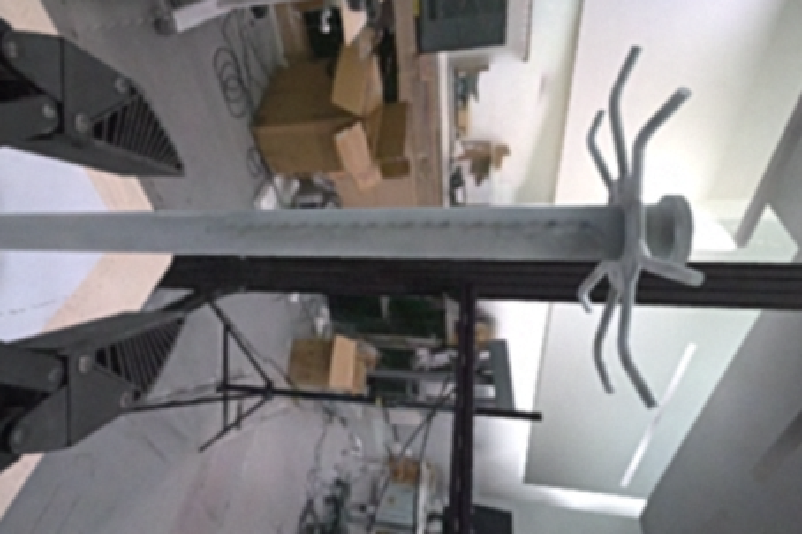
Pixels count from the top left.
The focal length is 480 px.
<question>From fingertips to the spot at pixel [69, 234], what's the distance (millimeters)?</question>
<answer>The spot at pixel [69, 234] is located 50 mm from the end effector's fingertips.</answer>
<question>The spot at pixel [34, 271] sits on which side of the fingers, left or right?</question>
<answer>Relative to the gripper, the spot at pixel [34, 271] is on the left.</answer>
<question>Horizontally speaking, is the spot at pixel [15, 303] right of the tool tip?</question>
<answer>No.</answer>
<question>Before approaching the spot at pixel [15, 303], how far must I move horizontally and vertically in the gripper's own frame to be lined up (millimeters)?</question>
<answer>The sideways and vertical offset from the gripper's axis to the spot at pixel [15, 303] is 219 mm to the left and 49 mm down.</answer>
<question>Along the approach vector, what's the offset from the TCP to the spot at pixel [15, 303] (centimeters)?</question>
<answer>In the pointing direction, the distance still to close between the jaws and the spot at pixel [15, 303] is 18.3 cm.</answer>
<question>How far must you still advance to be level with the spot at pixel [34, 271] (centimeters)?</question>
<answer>The approach depth from the fingertips to the spot at pixel [34, 271] is about 20.2 cm.</answer>
